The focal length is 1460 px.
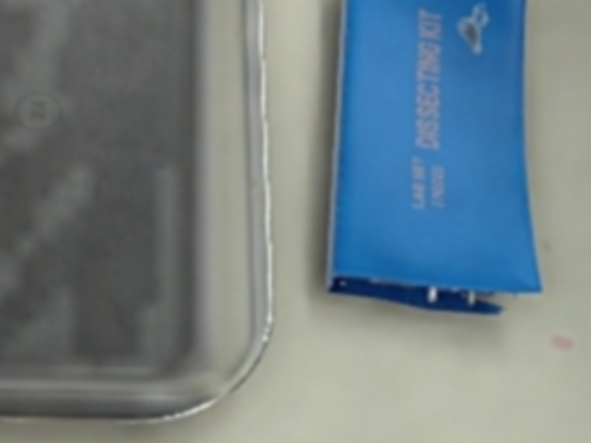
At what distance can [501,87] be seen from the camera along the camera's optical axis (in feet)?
2.18

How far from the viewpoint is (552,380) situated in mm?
605

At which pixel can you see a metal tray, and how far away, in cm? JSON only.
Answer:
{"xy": [16, 201], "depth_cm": 61.4}

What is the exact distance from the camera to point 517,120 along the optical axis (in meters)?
0.66

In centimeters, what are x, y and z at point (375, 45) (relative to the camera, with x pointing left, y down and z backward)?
(-3.6, -8.0, -66.0)

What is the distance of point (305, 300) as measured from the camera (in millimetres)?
609

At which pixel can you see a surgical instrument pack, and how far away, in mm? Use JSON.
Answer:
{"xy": [453, 73], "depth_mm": 662}

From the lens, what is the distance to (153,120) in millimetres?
643

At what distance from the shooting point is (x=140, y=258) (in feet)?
1.99

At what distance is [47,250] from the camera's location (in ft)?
1.98

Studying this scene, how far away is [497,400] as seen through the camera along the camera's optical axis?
23.50 inches

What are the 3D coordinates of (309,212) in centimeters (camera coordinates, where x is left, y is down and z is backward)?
(-0.6, -0.4, -63.1)
